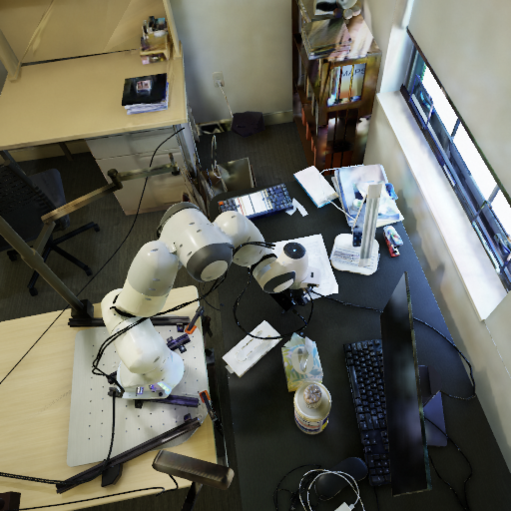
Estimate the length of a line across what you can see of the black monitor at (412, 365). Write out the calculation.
Actual size ≈ 53.4 cm
Opposite edges: (406, 271), (420, 491)
Size in the image = sqrt((420 - 406)^2 + (491 - 271)^2) = 220 px
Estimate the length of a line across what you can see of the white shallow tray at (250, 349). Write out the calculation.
Actual size ≈ 9.3 cm
Opposite edges: (242, 340), (259, 359)
Size in the image = sqrt((259 - 242)^2 + (359 - 340)^2) = 25 px
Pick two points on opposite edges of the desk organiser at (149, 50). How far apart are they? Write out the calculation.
Actual size ≈ 18.7 cm
Opposite edges: (139, 44), (170, 40)
Size in the image = sqrt((170 - 139)^2 + (44 - 40)^2) = 31 px
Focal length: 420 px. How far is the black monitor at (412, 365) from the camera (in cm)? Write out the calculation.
Distance from the camera = focal length * actual size / size in the image = 420 * 53.4 / 220 = 101.9 cm
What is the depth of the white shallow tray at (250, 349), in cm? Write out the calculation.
Distance from the camera = focal length * actual size / size in the image = 420 * 9.3 / 25 = 156.2 cm
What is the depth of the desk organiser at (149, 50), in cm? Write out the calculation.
Distance from the camera = focal length * actual size / size in the image = 420 * 18.7 / 31 = 253.4 cm
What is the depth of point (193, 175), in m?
2.614
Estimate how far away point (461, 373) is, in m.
1.410
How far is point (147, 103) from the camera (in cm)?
224.6
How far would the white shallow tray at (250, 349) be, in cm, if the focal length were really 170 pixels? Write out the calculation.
Distance from the camera = focal length * actual size / size in the image = 170 * 9.3 / 25 = 63.2 cm
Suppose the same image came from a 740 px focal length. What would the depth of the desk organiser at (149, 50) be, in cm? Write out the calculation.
Distance from the camera = focal length * actual size / size in the image = 740 * 18.7 / 31 = 446.4 cm
